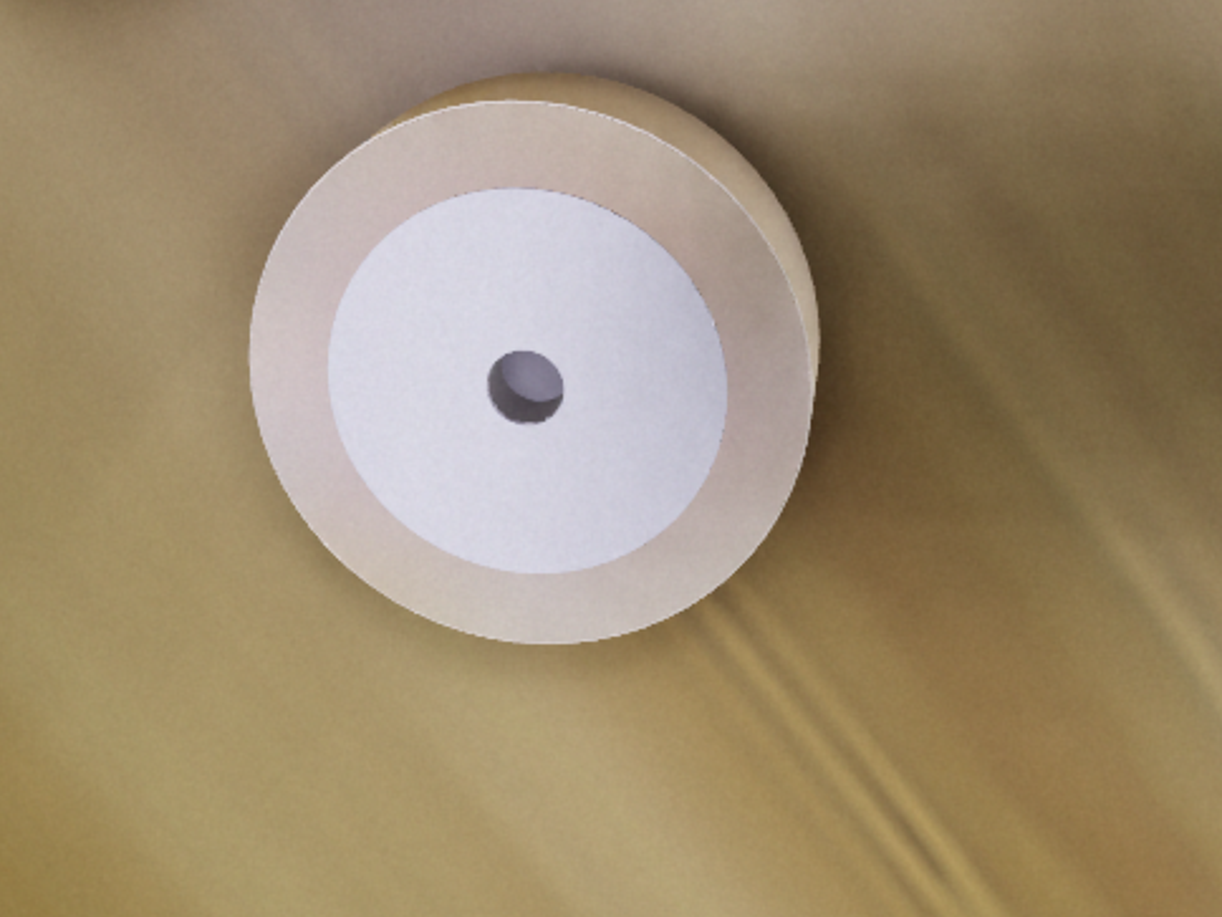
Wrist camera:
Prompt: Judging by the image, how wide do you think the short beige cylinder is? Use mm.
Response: About 81 mm.

